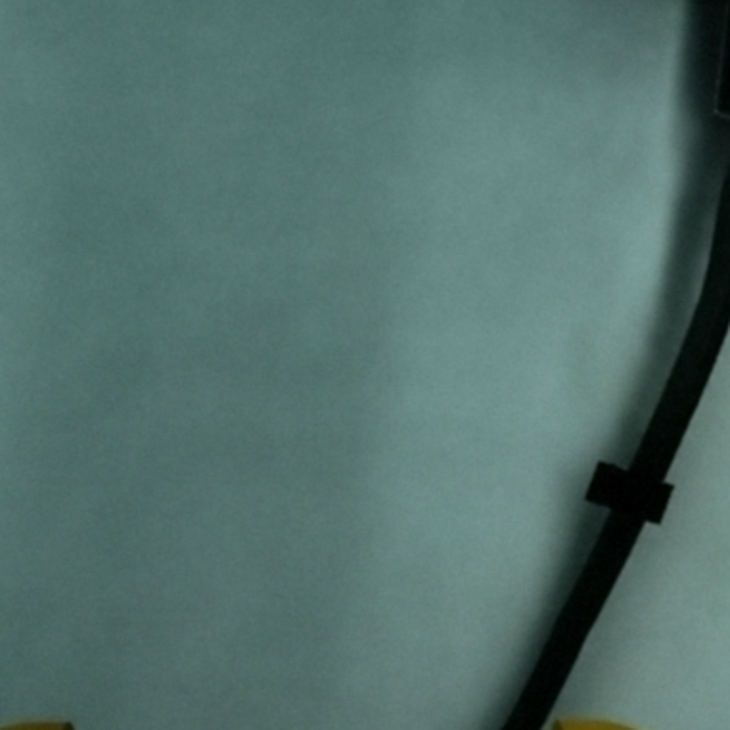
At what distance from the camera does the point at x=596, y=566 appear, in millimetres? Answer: 189 millimetres
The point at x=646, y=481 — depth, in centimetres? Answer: 18.1 centimetres
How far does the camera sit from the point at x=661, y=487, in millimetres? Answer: 182 millimetres
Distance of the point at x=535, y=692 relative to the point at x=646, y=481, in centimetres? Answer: 4.0 centimetres
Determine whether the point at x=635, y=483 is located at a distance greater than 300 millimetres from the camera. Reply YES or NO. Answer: NO
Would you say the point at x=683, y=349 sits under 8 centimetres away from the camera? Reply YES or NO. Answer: NO
